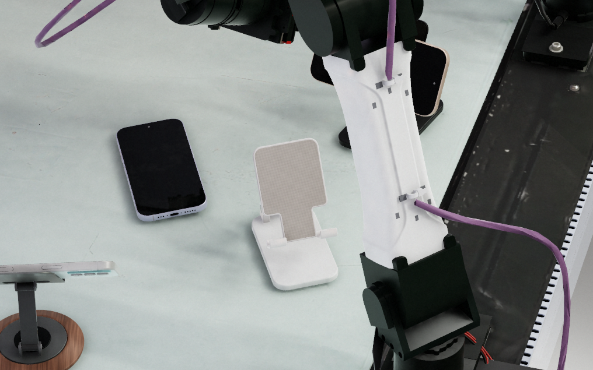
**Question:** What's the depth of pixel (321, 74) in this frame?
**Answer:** 232 cm

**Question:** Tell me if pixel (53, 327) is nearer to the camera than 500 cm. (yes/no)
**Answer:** yes

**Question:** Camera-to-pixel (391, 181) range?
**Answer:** 190 cm

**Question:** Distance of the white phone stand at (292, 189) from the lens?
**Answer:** 214 cm

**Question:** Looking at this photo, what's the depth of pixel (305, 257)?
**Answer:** 218 cm

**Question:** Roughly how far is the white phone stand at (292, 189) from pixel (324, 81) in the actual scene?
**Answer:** 21 cm

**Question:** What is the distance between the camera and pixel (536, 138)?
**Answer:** 231 cm

